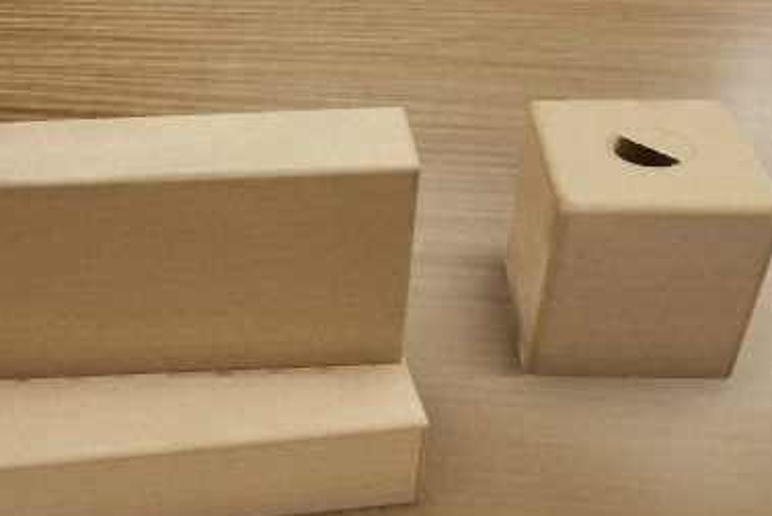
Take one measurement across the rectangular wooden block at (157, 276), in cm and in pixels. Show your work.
Physical span ~ 3.2 cm
Opposite edges: (151, 117), (161, 374)
Span in the image = sqrt((161 - 151)**2 + (374 - 117)**2) = 257 px
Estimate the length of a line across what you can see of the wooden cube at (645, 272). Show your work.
Physical span ~ 4.1 cm
Opposite edges: (645, 101), (645, 377)
Span in the image = 377 - 101 = 276 px
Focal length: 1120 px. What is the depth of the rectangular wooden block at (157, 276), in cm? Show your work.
Depth = focal length * physical span / span in the image = 1120 * 3.2 / 257 = 13.9 cm
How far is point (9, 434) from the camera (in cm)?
13.6
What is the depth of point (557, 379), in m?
0.163
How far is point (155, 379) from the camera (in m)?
0.143
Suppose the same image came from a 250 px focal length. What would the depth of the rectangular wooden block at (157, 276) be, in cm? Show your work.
Depth = focal length * physical span / span in the image = 250 * 3.2 / 257 = 3.1 cm
